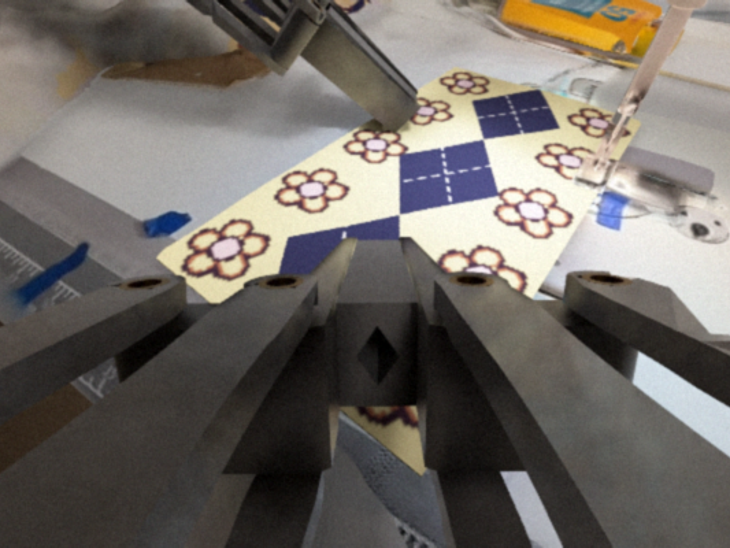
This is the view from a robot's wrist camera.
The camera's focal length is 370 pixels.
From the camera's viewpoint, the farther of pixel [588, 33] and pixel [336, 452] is pixel [588, 33].
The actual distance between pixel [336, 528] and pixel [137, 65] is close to 13 inches.
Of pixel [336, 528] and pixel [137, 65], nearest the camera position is pixel [336, 528].
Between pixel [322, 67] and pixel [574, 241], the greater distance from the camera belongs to pixel [322, 67].
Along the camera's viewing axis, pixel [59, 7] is 10 inches out.
